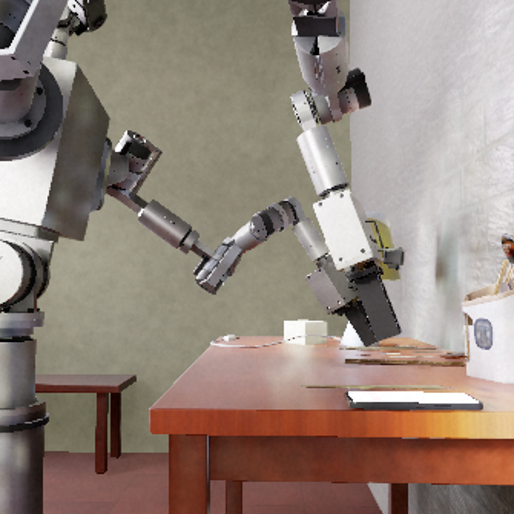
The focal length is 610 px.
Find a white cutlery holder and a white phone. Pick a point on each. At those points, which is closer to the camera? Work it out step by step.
White cutlery holder: pixel (491, 350), depth: about 96.6 cm
White phone: pixel (456, 399), depth: about 75.0 cm
Compare the depths: 75.0 < 96.6
Answer: white phone
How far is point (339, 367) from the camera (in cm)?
114.8
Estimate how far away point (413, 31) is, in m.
1.94
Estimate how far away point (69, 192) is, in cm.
99.4
